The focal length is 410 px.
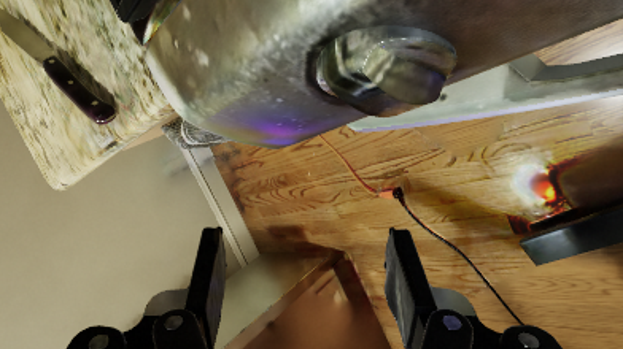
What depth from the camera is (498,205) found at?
115.7 centimetres

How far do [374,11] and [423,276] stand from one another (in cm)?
8.4

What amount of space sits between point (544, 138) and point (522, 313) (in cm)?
55.9

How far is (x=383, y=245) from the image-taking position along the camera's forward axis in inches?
59.54

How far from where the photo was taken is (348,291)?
1608 millimetres

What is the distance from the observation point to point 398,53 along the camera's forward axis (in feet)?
0.443

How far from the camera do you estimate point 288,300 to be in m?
1.449

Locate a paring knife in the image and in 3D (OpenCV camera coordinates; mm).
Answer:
(77, 89), at (-179, -65, 299)

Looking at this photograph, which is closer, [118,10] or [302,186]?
[118,10]

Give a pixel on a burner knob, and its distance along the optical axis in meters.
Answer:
[421,69], 0.146 meters

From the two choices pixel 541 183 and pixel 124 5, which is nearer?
pixel 124 5

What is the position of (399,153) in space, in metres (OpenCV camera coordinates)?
(0.276, -0.068, 1.296)

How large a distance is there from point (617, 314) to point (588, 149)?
0.449m

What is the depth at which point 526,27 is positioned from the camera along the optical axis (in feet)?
0.429

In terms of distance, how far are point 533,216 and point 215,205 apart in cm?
146.2

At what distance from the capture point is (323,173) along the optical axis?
1567 mm

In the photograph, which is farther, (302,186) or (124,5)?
(302,186)

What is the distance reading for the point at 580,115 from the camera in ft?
3.089

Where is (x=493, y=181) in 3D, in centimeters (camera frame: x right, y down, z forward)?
(49.4, 1.9, 113.8)
